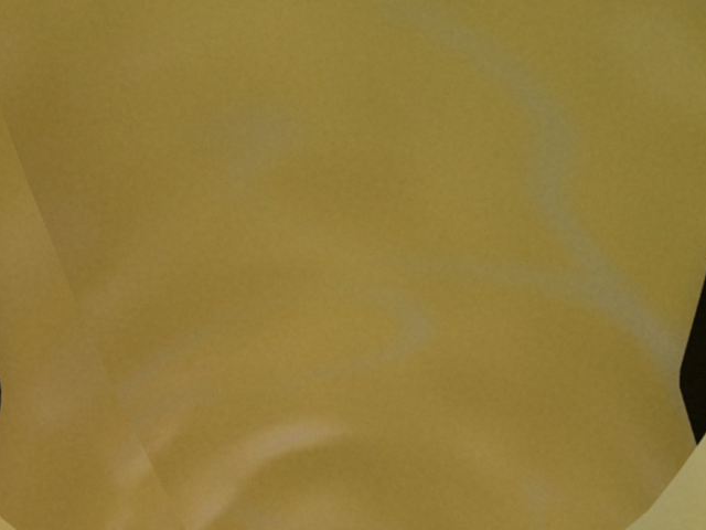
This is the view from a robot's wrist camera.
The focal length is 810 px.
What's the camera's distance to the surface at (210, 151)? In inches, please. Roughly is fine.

About 3in.

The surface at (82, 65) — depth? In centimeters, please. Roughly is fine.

About 7cm.

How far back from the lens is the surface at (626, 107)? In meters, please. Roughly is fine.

About 0.07m.

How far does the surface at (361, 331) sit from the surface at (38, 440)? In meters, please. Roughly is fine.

About 0.04m.

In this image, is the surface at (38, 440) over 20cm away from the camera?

Nope.

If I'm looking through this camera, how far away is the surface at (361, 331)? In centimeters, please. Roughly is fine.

About 11cm.

